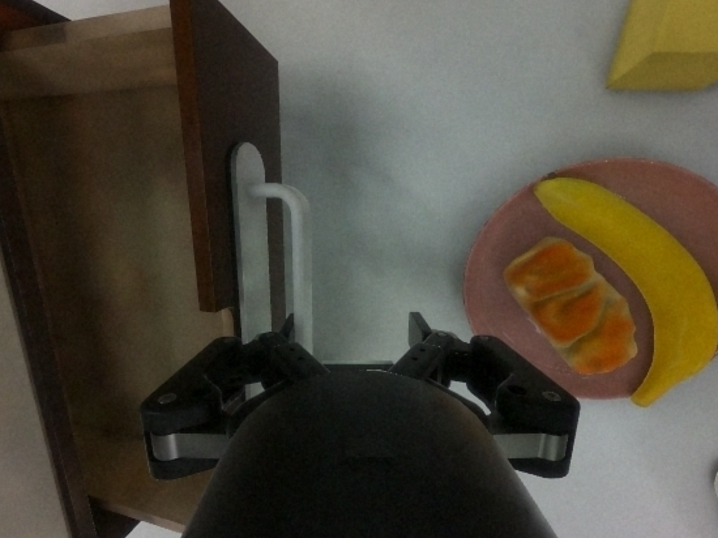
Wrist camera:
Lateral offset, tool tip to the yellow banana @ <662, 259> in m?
right: 0.223 m
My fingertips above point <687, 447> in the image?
yes
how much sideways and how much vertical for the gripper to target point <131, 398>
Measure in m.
left: 0.209 m; down: 0.099 m
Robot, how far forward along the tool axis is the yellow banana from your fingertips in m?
0.027 m
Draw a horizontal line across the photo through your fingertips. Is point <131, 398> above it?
no
